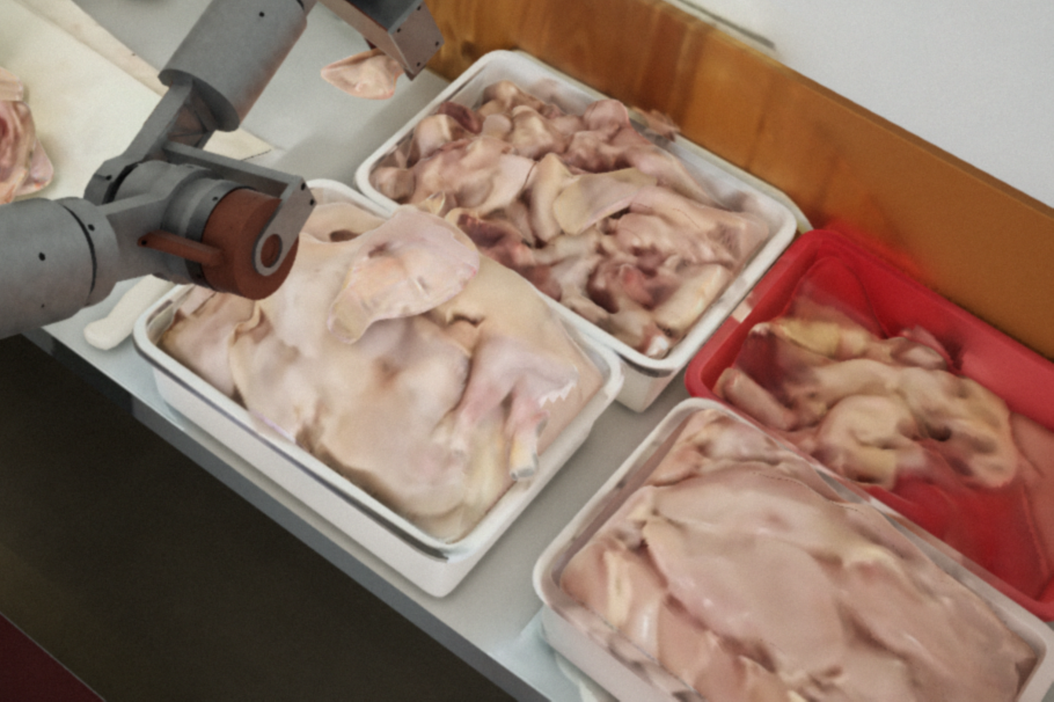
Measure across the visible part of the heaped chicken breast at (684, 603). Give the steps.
Actual size ≈ 14.6 cm
Edges: (594, 534), (742, 648)
Apparent size = sqrt((742 - 594)^2 + (648 - 534)^2) = 187 px
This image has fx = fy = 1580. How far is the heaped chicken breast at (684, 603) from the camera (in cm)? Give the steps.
Distance = focal length * actual size / apparent size = 1580 * 14.6 / 187 = 123.4 cm
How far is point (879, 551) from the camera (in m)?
1.266
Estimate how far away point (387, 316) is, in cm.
132.9
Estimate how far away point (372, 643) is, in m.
2.314
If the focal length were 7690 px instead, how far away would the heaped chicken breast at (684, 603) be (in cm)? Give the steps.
Distance = focal length * actual size / apparent size = 7690 * 14.6 / 187 = 600.4 cm
